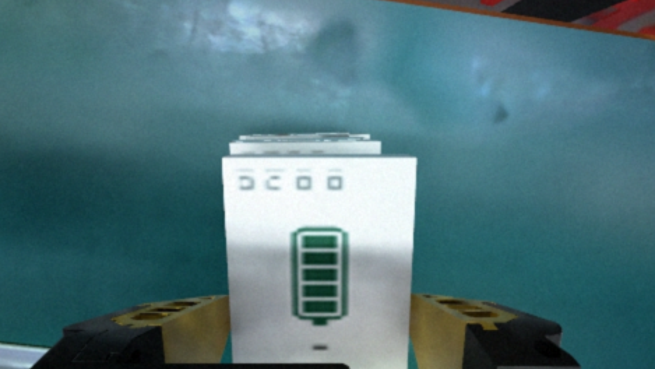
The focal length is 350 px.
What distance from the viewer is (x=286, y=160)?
0.140 metres

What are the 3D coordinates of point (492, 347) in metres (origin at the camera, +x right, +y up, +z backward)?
(0.041, -0.040, -0.088)

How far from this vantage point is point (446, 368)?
0.113 m

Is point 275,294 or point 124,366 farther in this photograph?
point 275,294

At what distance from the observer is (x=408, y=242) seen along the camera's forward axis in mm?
146

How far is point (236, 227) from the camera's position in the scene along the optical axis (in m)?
0.145

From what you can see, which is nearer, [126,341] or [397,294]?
[126,341]

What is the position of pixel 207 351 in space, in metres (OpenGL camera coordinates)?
(-0.044, -0.062, -0.131)

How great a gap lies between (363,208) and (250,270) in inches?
2.14

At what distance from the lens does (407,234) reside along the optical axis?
0.146 m

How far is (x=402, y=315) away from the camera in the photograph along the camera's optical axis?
152 millimetres

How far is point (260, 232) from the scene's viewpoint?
14.6 centimetres

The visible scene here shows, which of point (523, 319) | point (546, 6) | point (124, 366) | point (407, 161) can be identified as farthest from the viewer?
point (546, 6)

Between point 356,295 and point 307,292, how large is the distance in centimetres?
2.1

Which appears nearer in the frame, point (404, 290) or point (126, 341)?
point (126, 341)

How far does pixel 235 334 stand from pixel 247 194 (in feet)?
0.206

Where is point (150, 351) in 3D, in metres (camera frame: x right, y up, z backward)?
(-0.046, -0.043, -0.092)

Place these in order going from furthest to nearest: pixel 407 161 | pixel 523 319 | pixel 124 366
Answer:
pixel 407 161, pixel 523 319, pixel 124 366

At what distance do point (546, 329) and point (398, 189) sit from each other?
0.067m

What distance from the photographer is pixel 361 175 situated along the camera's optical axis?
141 millimetres

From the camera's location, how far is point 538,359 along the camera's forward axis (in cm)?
8.4

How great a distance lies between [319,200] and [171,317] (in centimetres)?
6.6
